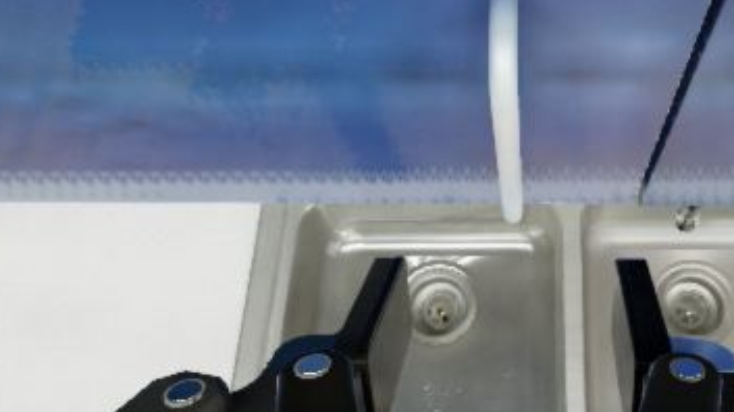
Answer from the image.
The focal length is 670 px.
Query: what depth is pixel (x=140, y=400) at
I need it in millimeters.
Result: Depth: 116 mm.
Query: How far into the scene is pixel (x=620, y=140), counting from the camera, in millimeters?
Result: It's about 229 mm away.
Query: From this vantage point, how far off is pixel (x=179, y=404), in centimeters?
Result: Roughly 11.3 cm.
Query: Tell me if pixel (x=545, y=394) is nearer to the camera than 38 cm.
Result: Nope
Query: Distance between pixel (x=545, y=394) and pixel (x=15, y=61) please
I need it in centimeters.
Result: Around 81.8 cm, point to point.
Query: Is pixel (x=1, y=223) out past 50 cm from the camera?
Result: Yep
